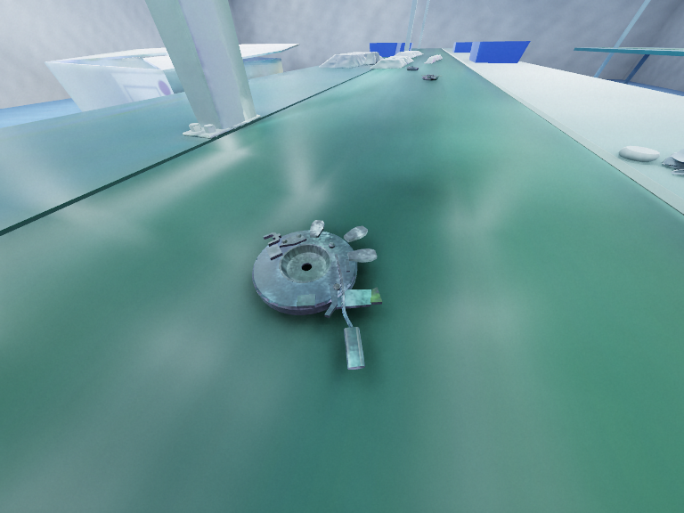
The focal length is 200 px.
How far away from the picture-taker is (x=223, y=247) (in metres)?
0.10

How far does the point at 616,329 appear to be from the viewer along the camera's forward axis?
70 mm

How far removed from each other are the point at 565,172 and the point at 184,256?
26.2cm

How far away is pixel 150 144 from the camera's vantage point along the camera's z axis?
0.20 meters

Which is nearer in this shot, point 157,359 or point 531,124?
point 157,359

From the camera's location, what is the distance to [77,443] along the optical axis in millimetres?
51

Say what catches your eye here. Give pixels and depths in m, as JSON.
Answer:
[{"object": "small white disc", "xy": [650, 155], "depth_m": 0.156}, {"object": "white post", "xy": [214, 44], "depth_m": 0.191}]

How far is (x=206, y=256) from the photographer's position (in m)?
0.10

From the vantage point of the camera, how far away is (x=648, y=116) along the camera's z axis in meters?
0.26

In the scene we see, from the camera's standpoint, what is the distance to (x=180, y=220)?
115mm

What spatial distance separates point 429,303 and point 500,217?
0.08 metres

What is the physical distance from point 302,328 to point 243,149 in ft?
0.64

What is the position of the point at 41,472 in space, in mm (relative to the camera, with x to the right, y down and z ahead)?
(-71, 51, 47)

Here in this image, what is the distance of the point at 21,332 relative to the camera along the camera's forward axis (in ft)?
0.23

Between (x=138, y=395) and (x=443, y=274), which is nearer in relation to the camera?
(x=138, y=395)

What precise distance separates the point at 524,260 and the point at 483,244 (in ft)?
0.06

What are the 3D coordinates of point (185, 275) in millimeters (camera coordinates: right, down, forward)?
(-68, 8, 88)

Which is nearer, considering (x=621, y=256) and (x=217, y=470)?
(x=217, y=470)
